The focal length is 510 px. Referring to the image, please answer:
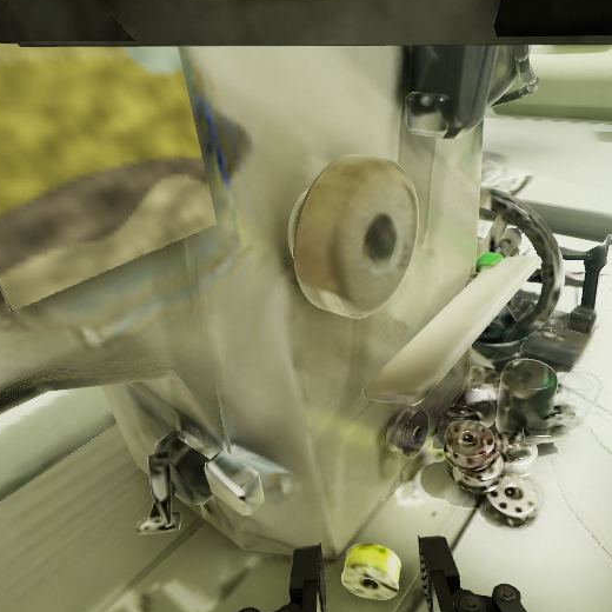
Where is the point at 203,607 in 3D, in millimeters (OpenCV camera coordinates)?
(-37, 111, 190)

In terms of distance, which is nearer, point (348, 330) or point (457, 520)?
point (348, 330)

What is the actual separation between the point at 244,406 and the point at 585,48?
2.601 ft

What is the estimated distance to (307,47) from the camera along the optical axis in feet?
0.408

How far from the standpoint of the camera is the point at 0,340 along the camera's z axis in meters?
0.098

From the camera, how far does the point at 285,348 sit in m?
0.149

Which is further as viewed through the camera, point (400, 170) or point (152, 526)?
point (152, 526)

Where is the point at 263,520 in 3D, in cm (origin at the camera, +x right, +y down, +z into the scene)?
(-1.6, 8.1, 19.3)

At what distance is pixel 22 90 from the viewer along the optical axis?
0.083m

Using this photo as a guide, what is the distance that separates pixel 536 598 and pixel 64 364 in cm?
17.5

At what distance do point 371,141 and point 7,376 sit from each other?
11.1 cm

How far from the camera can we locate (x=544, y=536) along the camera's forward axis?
0.641 feet

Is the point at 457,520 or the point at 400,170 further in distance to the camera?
the point at 457,520

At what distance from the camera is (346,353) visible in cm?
17.0

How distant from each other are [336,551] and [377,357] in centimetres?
7.9

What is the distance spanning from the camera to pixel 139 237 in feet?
0.337

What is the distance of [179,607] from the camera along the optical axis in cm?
19.1
